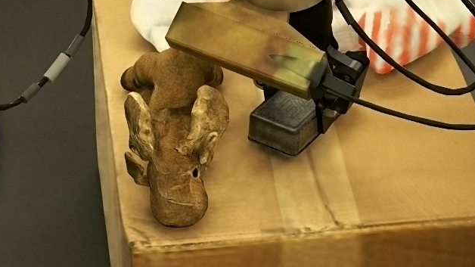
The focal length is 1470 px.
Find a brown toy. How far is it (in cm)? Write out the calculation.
Location: (161, 132)
Edge pixels: (129, 139), (222, 134)
Apparent span = √((222 - 129)² + (139 - 134)²) = 93 px
Physical span ≈ 8.2 cm
Depth = focal length × physical span / apparent span = 1470 × 8.2 / 93 = 129.6 cm
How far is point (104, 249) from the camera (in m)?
1.639
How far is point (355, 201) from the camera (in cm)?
128.6
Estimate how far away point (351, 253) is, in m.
1.270
